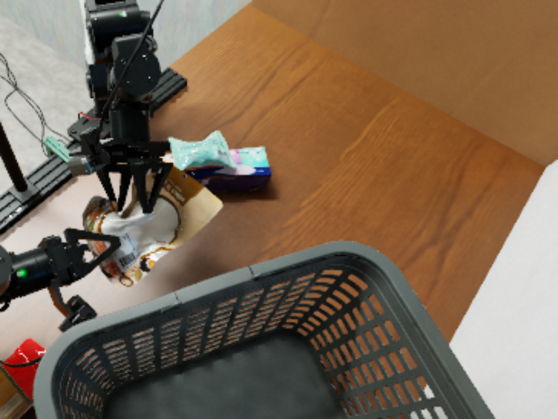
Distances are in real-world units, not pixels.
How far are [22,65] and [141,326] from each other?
1921 mm

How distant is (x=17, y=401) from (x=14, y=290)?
8.13 inches

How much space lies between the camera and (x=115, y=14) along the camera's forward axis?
21.32 inches

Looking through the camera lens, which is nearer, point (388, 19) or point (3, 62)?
point (388, 19)

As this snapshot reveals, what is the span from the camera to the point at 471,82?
3.581ft

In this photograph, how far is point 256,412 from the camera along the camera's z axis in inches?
25.93

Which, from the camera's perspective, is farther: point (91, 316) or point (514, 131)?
point (514, 131)

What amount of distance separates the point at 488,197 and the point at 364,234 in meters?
0.304

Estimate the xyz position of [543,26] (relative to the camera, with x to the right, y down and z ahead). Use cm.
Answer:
(45.1, -32.5, 96.6)

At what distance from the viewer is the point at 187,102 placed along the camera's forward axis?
983 mm

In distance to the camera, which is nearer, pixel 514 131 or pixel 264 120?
pixel 264 120

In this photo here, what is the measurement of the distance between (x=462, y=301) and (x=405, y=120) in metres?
0.439

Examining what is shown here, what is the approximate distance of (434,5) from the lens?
3.341 ft

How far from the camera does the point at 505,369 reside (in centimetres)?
64.5

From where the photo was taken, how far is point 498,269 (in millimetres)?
924

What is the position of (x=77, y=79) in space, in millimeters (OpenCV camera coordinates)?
(-950, -614, 1875)

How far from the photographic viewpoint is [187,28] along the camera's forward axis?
1.445 meters
